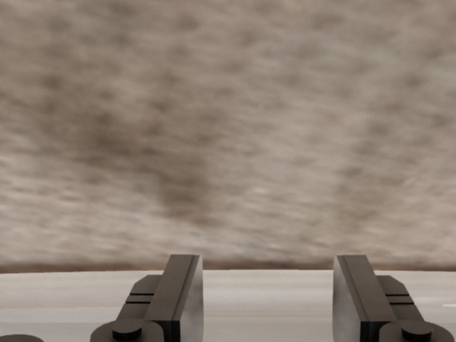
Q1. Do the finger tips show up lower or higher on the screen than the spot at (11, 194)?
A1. lower

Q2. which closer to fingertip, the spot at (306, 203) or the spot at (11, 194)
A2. spot at (306, 203)

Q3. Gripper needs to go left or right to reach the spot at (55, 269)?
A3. left

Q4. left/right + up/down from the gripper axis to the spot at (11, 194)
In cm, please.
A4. 6.4 to the left, 2.0 up

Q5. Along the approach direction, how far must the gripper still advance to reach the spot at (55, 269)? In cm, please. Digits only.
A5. 4.4

